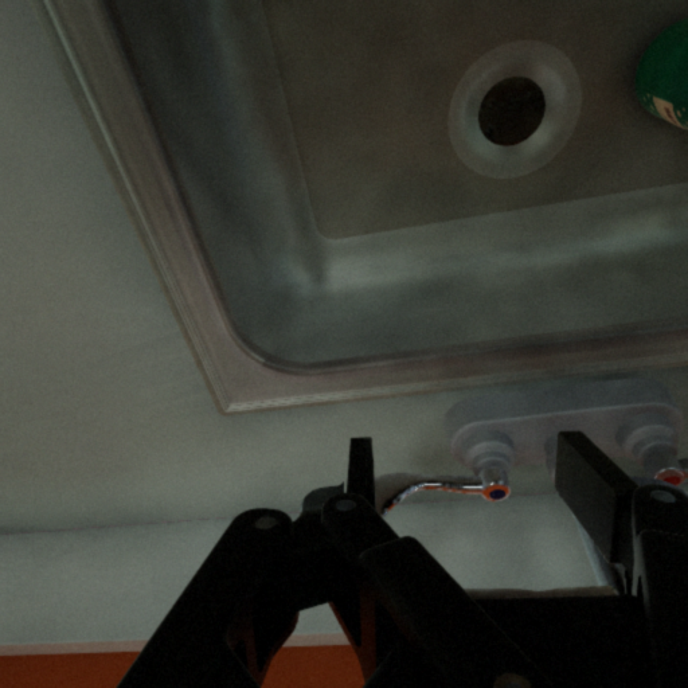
Quick one: depth of the faucet handle at pixel (499, 485) in cm? Reply in plain English.
Answer:
The depth is 31.0 cm.
Quick one: depth of pixel (300, 383) in cm? Reply in plain English.
Answer:
The depth is 35.6 cm.
Quick one: depth of pixel (536, 487) in cm? Reply in plain English.
Answer:
The depth is 40.7 cm.
Quick one: depth of pixel (450, 254) in cm? Reply in plain English.
Answer:
The depth is 40.4 cm.
Quick one: depth of pixel (118, 511) in cm? Reply in plain English.
Answer:
The depth is 46.0 cm.
Quick one: depth of pixel (303, 519) in cm? Reply in plain English.
Answer:
The depth is 12.2 cm.
